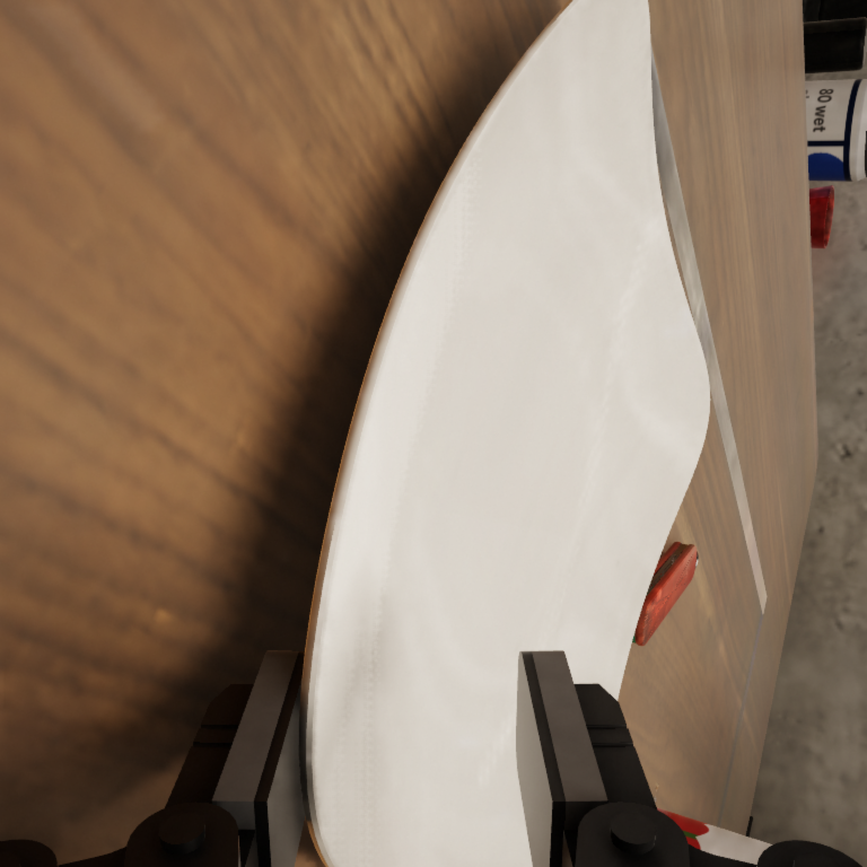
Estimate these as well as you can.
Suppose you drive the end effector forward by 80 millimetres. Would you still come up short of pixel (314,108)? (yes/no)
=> No
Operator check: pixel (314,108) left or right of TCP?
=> left
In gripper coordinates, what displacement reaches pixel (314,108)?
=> 17 millimetres to the left, 91 millimetres up, 44 millimetres forward
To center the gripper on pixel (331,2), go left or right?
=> left
